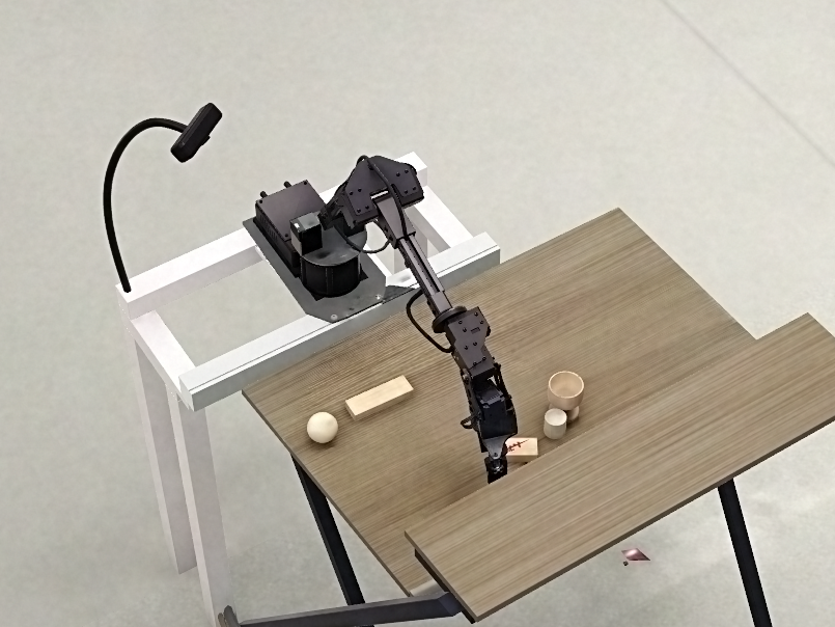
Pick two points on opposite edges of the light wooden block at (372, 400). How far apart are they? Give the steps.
Physical size ≈ 9.3 cm
Edges: (348, 411), (409, 384)
Apparent size = √((409 − 348)² + (411 − 384)²) = 67 px
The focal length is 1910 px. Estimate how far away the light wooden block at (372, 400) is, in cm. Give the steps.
Distance = focal length × physical size / apparent size = 1910 × 9.3 / 67 = 265.1 cm
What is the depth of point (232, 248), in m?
2.807
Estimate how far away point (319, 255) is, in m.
2.674
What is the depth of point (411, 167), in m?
2.445
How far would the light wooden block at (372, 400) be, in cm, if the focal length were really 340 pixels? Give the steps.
Distance = focal length × physical size / apparent size = 340 × 9.3 / 67 = 47.2 cm
